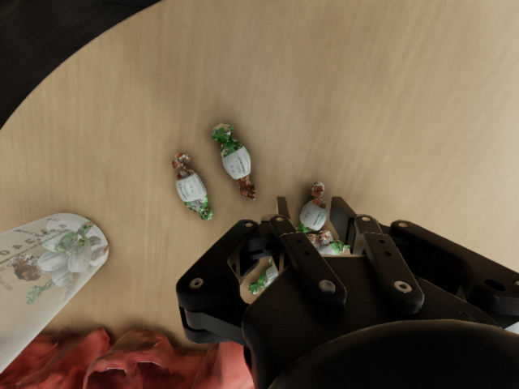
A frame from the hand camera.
Q: Please find the distance between the point at x=215, y=168 and the gripper's fingertips.
[a] 2.7 cm
[b] 8.2 cm
[c] 4.7 cm
[d] 1.5 cm
A: [b] 8.2 cm
Q: How far past the fingertips, in the pointing direction, is the point at x=161, y=50?
[a] 3.5 cm
[b] 1.6 cm
A: [b] 1.6 cm
Q: Shift needed to aim at the point at x=456, y=122, excluding any forward motion?
[a] 10.6 cm right / 6.5 cm down
[b] 10.6 cm left / 6.5 cm up
[c] 10.6 cm right / 6.5 cm up
[d] 10.6 cm left / 6.5 cm down
A: [c] 10.6 cm right / 6.5 cm up
Q: Side of the point at x=161, y=50 with respect to the end effector: left or right?
[a] left
[b] right
A: [a] left
Q: In this wrist-cam shot, should you move up or down to point straight at the point at x=161, y=50?
[a] down
[b] up
A: [b] up
